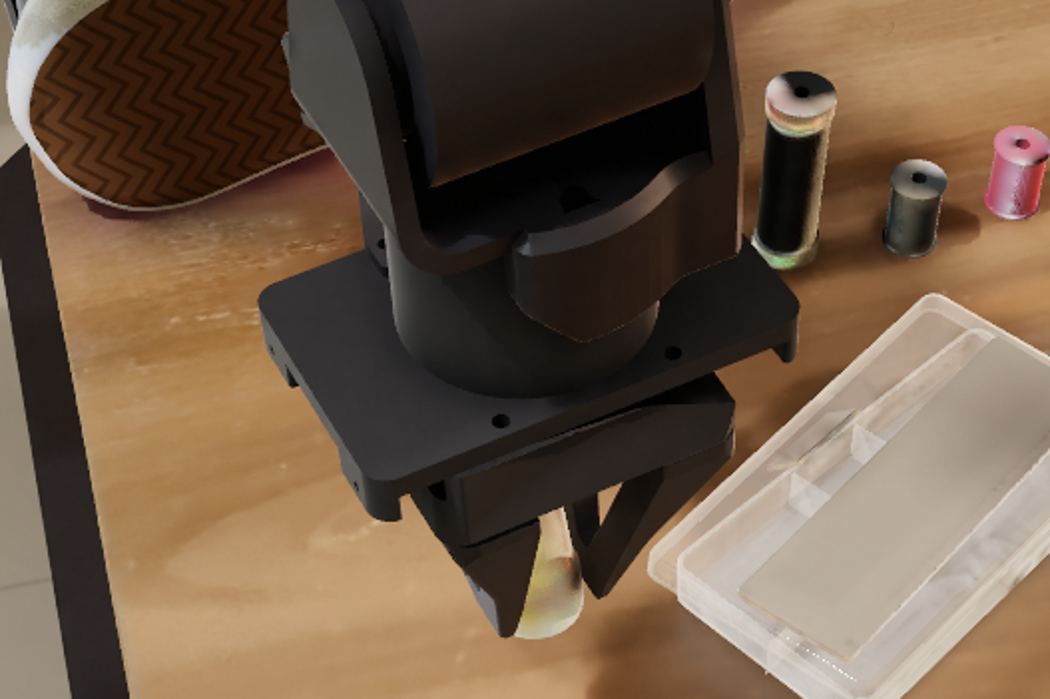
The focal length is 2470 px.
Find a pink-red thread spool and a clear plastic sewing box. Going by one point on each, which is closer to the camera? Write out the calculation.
Pink-red thread spool: pixel (1017, 182), depth: about 75.9 cm
Clear plastic sewing box: pixel (947, 407), depth: about 68.8 cm
Depths: 68.8 < 75.9
Closer to the camera: clear plastic sewing box
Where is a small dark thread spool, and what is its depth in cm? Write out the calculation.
Position in the image: (907, 208)
Edges: (908, 258), (921, 159)
Apparent span = sqrt((921 - 908)^2 + (258 - 159)^2) = 100 px
Physical span: about 3.1 cm
Depth = focal length * physical span / apparent span = 2470 * 3.1 / 100 = 76.6 cm
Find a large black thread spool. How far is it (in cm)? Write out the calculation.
Position in the image: (774, 233)
Edges: (763, 166), (822, 174)
Apparent span = sqrt((822 - 763)^2 + (174 - 166)^2) = 60 px
Physical span: about 1.7 cm
Depth = focal length * physical span / apparent span = 2470 * 1.7 / 60 = 70.0 cm
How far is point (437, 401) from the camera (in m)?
0.513
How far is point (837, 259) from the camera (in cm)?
76.2
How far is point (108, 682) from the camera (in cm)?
131.1
